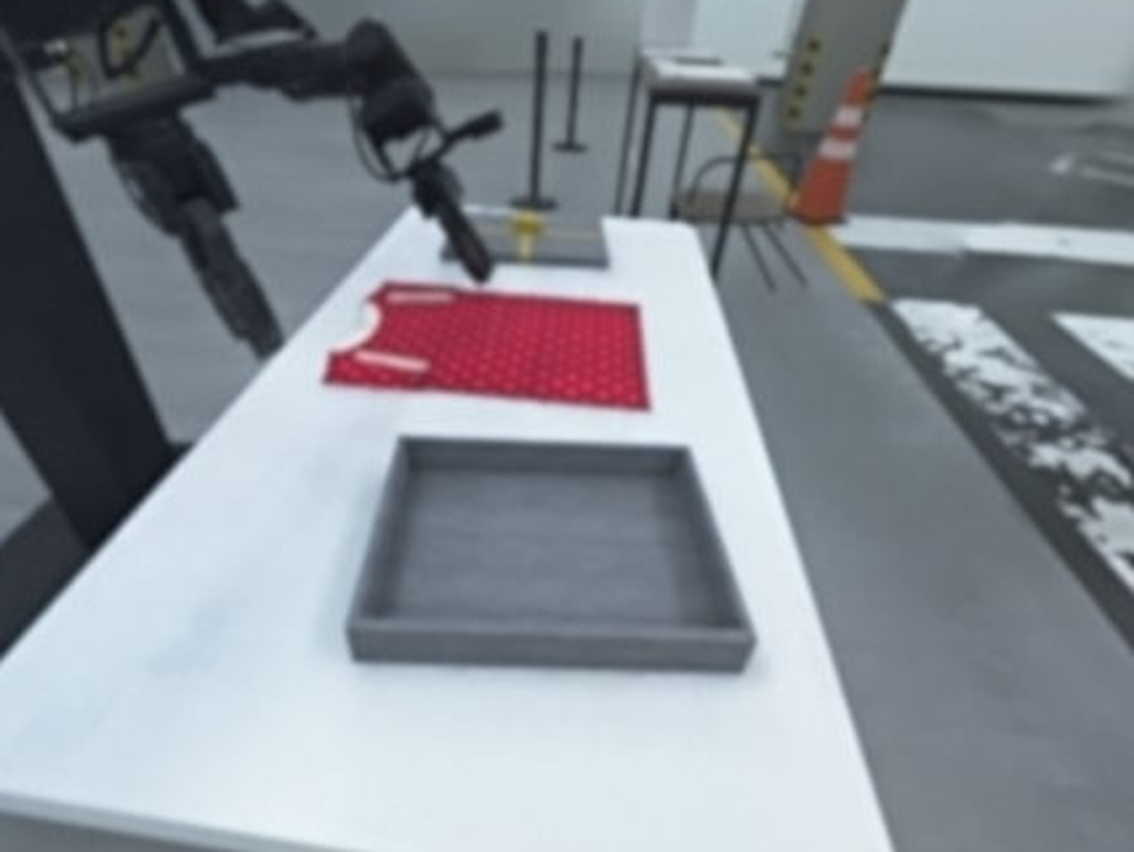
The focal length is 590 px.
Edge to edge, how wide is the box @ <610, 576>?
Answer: about 286 mm
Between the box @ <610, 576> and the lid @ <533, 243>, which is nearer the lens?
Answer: the box
